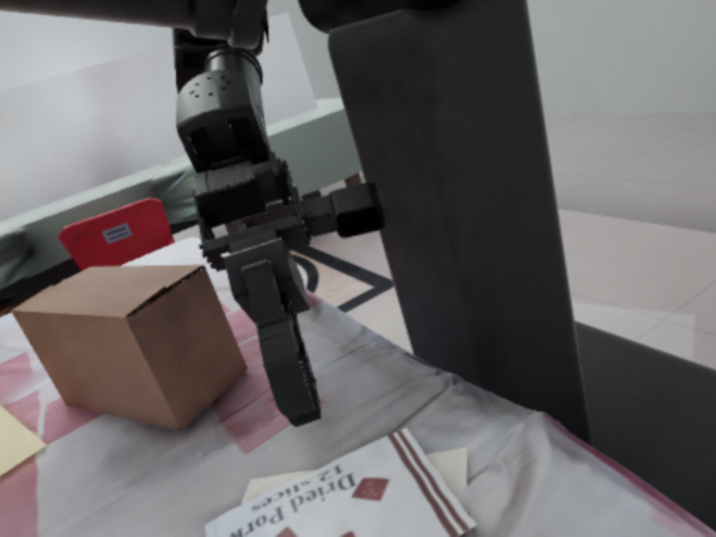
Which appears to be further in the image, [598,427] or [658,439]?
[598,427]

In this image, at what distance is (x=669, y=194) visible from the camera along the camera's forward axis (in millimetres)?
1999

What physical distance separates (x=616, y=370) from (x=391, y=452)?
55.2cm

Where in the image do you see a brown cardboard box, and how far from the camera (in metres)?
(142,349), 0.553 metres

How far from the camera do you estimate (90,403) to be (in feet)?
2.197

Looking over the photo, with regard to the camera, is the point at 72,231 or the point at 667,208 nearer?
the point at 72,231

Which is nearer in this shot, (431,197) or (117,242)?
(431,197)

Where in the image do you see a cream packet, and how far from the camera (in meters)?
(457,464), 0.435 meters

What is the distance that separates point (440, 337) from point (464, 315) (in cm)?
7.3

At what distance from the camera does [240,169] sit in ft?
1.891

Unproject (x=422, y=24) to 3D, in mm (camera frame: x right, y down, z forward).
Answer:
(53, -198, 467)

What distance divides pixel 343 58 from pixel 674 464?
0.605m

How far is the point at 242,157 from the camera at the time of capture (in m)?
0.586

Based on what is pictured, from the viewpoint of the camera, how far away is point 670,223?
1803 mm

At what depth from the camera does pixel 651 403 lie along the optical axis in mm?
785

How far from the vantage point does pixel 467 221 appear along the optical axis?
53.2 cm

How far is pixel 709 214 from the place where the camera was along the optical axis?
1785mm

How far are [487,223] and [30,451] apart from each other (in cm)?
53.9

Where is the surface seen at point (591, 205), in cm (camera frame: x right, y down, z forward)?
(86.1, -23.4, 210.4)
